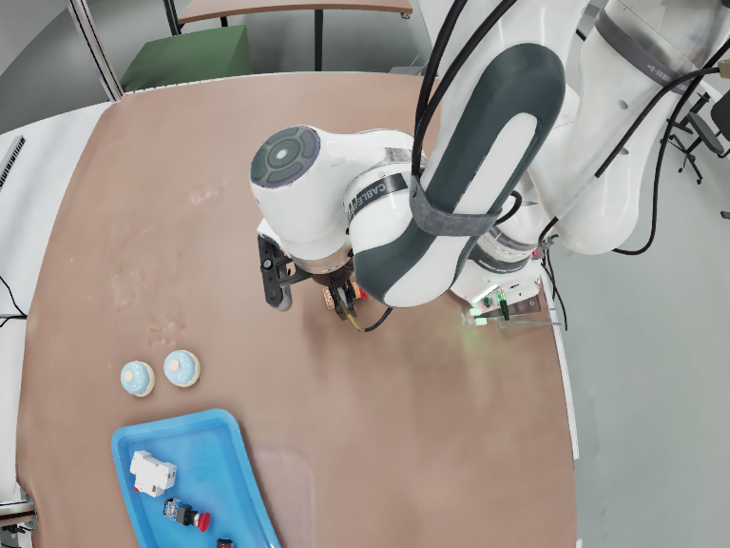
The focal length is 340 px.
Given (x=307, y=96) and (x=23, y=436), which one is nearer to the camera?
(x=23, y=436)

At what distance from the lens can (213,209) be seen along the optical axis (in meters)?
0.684

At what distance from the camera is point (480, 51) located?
0.459 ft

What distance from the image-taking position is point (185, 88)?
854 millimetres

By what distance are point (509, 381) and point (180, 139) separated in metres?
0.966

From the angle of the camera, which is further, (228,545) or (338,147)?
(228,545)

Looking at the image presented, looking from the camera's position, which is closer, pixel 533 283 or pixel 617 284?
pixel 533 283

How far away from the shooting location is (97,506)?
1.332 feet

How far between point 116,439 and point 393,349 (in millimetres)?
544

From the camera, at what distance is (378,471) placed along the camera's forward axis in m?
0.512

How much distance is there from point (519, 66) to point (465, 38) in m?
0.032

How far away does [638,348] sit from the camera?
1.444 meters

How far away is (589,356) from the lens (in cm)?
140.7

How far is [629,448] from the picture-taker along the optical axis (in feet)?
3.995

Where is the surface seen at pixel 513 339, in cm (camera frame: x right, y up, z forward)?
(29.7, -13.0, 62.9)

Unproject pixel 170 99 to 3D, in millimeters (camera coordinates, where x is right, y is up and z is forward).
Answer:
(-594, 533, 830)

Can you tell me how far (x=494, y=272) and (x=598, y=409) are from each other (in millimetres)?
1376

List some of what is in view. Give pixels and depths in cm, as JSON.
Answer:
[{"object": "red push button", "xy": [198, 519], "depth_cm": 41.2}, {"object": "blue bell", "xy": [134, 382], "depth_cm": 48.8}]
